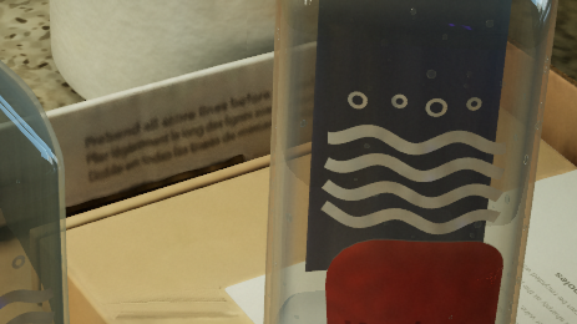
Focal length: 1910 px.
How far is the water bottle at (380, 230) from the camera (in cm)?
43.7
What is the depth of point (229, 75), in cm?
61.3
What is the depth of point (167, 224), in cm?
55.8
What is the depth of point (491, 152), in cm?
41.9
